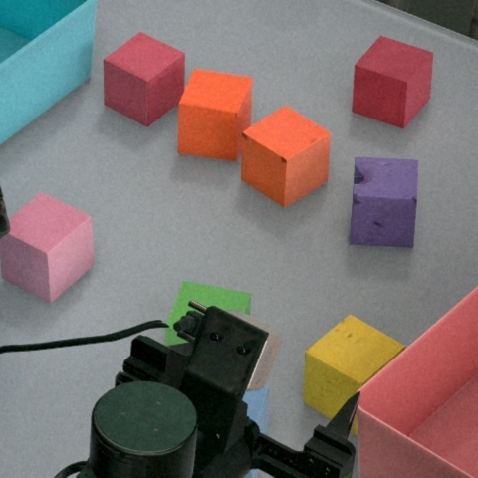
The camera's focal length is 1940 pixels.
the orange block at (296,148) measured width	0.10 m
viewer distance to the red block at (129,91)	1.92 m
